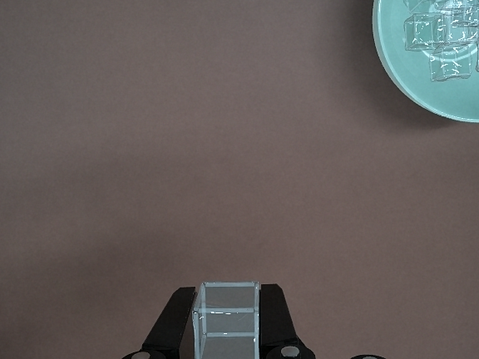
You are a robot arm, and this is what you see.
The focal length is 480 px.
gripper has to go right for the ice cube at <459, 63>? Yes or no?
Yes

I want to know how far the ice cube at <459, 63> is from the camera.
32.5cm, roughly.

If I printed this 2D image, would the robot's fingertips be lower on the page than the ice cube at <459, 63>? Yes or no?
Yes.

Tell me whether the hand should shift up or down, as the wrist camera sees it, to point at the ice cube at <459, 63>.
Move the hand up.

